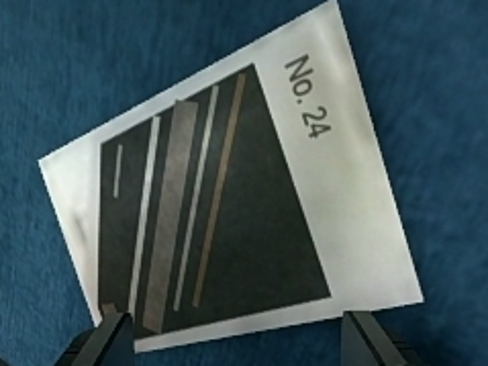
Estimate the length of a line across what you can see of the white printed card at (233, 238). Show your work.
Physical size ~ 9.1 cm
Opposite edges: (186, 77), (260, 331)
Size in the image = sqrt((260 - 186)**2 + (331 - 77)**2) = 265 px
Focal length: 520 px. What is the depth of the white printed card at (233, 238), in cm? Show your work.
Depth = focal length * physical size / size in the image = 520 * 9.1 / 265 = 17.9 cm
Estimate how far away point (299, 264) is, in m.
0.168
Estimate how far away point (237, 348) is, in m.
0.191
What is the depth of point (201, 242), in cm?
18.6
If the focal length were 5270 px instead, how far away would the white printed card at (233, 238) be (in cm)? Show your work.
Depth = focal length * physical size / size in the image = 5270 * 9.1 / 265 = 181.0 cm
